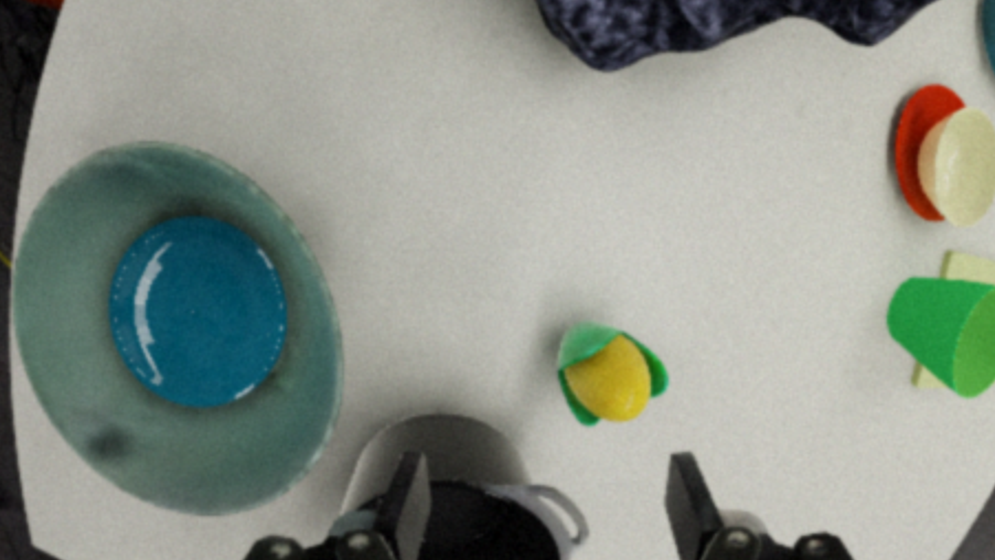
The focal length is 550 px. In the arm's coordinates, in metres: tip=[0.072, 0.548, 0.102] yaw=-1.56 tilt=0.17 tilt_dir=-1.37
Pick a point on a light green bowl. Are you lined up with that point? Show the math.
Light green bowl: pixel (89, 210)
Spot straight below the gripper: (501, 322)
Offset right in the image ≈ -0.196 m
Offset up in the image ≈ 0.080 m
Image right, in the arm's axes = (cos(yaw), sin(yaw)) = (cos(-1.56), sin(-1.56)) = (0.011, -1.000)
Image up, in the arm's axes = (-sin(yaw), cos(yaw)) = (1.000, 0.011)
Move = offset right × image right + offset up × image up = -0.196 × (0.011, -1.000) + 0.080 × (1.000, 0.011) = (0.078, 0.197) m
Goal = tip + move = (0.072, 0.548) + (0.078, 0.197) = (0.150, 0.745) m
Distance to move = √(0.078² + 0.197²) = 0.212 m
Lined up (within 0.02 m)? 0.212 ≥ 0.02, so no
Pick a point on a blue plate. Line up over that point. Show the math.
Blue plate: pixel (212, 327)
Spot straight below the gripper: (501, 322)
Offset right in the image ≈ -0.155 m
Offset up in the image ≈ 0.011 m
Image right, in the arm's axes = (cos(yaw), sin(yaw)) = (cos(-1.56), sin(-1.56)) = (0.011, -1.000)
Image up, in the arm's axes = (-sin(yaw), cos(yaw)) = (1.000, 0.011)
Move = offset right × image right + offset up × image up = -0.155 × (0.011, -1.000) + 0.011 × (1.000, 0.011) = (0.009, 0.155) m
Goal = tip + move = (0.072, 0.548) + (0.009, 0.155) = (0.081, 0.703) m
Distance to move = √(0.009² + 0.155²) = 0.155 m
Lined up before moving (within 0.02 m)? 0.155 ≥ 0.02, so no
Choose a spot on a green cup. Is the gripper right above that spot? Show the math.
Green cup: pixel (954, 314)
Spot straight below the gripper: (501, 322)
Offset right in the image ≈ 0.269 m
Offset up in the image ≈ 0.010 m
Image right, in the arm's axes = (cos(yaw), sin(yaw)) = (cos(-1.56), sin(-1.56)) = (0.011, -1.000)
Image up, in the arm's axes = (-sin(yaw), cos(yaw)) = (1.000, 0.011)
Move = offset right × image right + offset up × image up = 0.269 × (0.011, -1.000) + 0.010 × (1.000, 0.011) = (0.013, -0.269) m
Goal = tip + move = (0.072, 0.548) + (0.013, -0.269) = (0.085, 0.279) m
Distance to move = √(0.013² + (-0.269)²) = 0.269 m
Lined up (within 0.02 m)? 0.269 ≥ 0.02, so no
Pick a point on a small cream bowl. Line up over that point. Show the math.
Small cream bowl: pixel (971, 175)
Spot straight below the gripper: (501, 322)
Offset right in the image ≈ 0.337 m
Offset up in the image ≈ 0.095 m
Image right, in the arm's axes = (cos(yaw), sin(yaw)) = (cos(-1.56), sin(-1.56)) = (0.011, -1.000)
Image up, in the arm's axes = (-sin(yaw), cos(yaw)) = (1.000, 0.011)
Move = offset right × image right + offset up × image up = 0.337 × (0.011, -1.000) + 0.095 × (1.000, 0.011) = (0.099, -0.336) m
Goal = tip + move = (0.072, 0.548) + (0.099, -0.336) = (0.171, 0.212) m
Distance to move = √(0.099² + (-0.336)²) = 0.350 m
Lined up before moving (within 0.02 m)? 0.350 ≥ 0.02, so no
